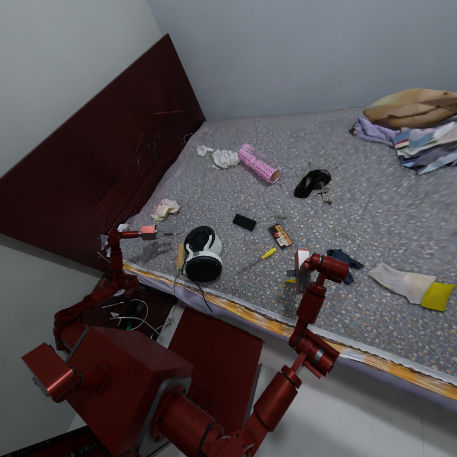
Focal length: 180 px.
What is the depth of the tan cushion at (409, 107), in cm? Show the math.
Real size ≈ 21.5 cm
Edges: (408, 89), (411, 127)
Size in the image = √((411 − 408)² + (127 − 89)²) = 38 px
Distance from the camera = focal length × real size / size in the image = 180 × 21.5 / 38 = 101.8 cm
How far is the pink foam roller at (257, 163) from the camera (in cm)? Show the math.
Real size ≈ 11.2 cm
Edges: (253, 169), (264, 156)
Size in the image = √((264 − 253)² + (169 − 156)²) = 17 px
Distance from the camera = focal length × real size / size in the image = 180 × 11.2 / 17 = 118.6 cm
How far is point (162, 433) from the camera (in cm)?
45.8
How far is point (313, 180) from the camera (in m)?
1.131
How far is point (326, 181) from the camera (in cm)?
111.1
